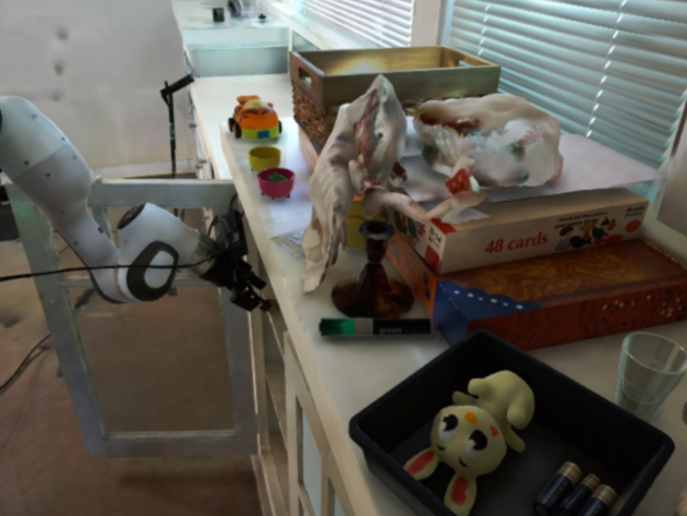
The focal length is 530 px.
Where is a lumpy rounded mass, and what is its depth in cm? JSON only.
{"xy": [493, 142], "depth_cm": 54.3}
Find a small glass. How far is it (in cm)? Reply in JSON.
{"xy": [642, 361], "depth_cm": 47.7}
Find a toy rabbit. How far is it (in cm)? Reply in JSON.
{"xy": [459, 435], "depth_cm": 39.2}
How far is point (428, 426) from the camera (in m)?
0.448
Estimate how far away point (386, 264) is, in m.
0.676
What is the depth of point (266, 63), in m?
2.436
